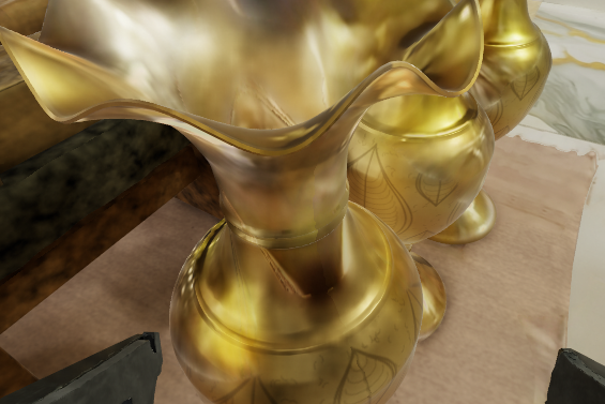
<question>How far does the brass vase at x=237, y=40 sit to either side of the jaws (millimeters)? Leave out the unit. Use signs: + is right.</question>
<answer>-41</answer>
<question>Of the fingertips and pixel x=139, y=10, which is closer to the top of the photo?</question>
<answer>pixel x=139, y=10</answer>
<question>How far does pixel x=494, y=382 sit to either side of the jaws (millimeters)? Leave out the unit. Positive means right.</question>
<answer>121</answer>
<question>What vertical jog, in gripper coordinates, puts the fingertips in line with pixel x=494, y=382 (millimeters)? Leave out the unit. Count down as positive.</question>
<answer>215</answer>
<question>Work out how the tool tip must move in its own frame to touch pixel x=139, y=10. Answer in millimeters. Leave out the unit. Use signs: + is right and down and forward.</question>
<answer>[-67, -76, 62]</answer>
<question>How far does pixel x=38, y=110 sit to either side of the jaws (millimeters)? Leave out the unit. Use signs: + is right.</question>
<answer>-166</answer>
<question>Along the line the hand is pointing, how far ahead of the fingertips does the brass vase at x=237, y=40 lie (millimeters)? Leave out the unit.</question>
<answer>77</answer>
